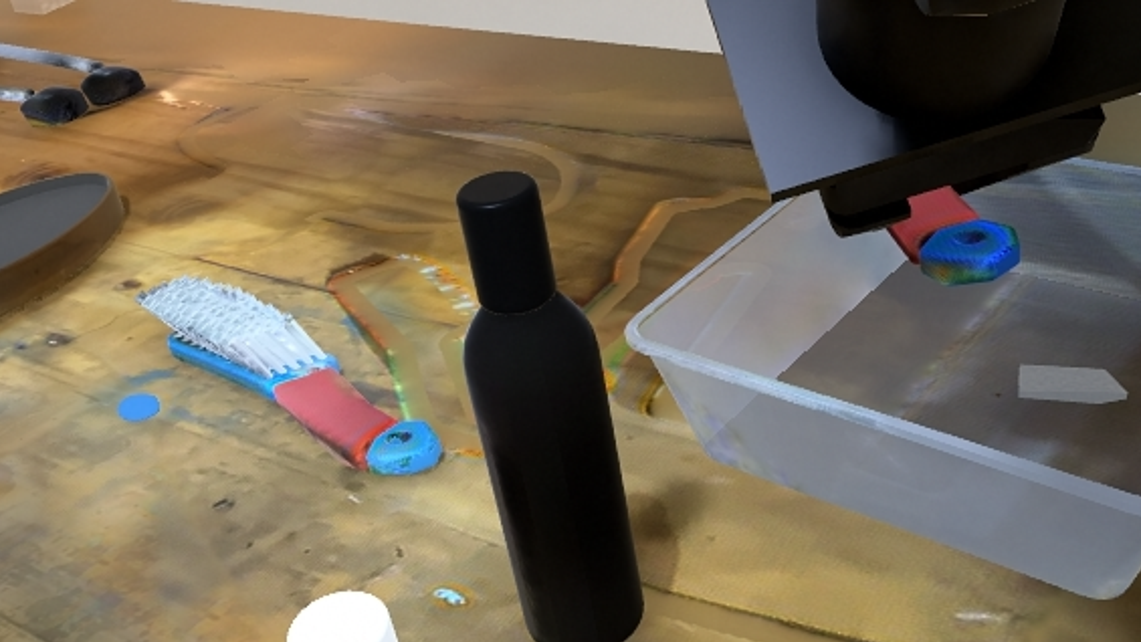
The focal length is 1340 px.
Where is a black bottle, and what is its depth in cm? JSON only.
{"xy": [556, 443], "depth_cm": 35.3}
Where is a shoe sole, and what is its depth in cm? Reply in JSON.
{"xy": [43, 237], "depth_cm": 68.4}
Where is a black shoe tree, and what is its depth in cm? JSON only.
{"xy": [49, 108], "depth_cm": 85.5}
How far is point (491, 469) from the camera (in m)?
0.368
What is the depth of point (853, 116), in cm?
32.4
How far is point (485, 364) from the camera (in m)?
0.345
